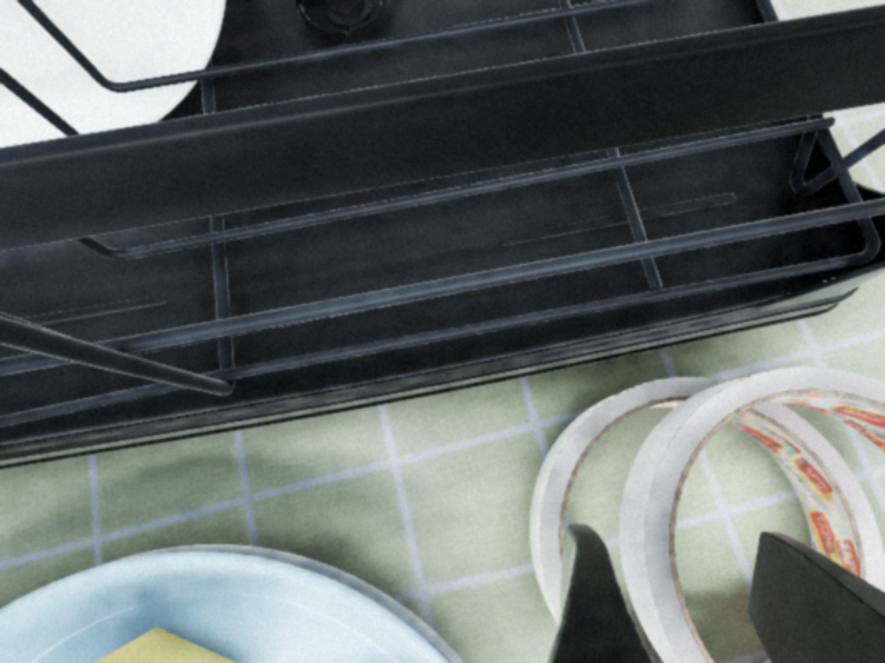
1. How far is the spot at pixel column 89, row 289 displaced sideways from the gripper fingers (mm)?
Left by 170 mm.
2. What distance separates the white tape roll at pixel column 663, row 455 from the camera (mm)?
122 mm.
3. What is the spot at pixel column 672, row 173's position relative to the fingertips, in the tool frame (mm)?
Right by 24 mm, up by 93 mm, forward by 79 mm.
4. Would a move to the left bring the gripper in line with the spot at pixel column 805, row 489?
No.
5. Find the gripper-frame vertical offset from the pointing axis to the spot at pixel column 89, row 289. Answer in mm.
Up by 55 mm.
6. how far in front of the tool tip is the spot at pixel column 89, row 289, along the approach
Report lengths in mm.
56 mm.
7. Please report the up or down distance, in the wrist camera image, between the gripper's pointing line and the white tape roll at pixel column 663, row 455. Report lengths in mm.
Up by 19 mm.
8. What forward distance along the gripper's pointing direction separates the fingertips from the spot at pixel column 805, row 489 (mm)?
40 mm.
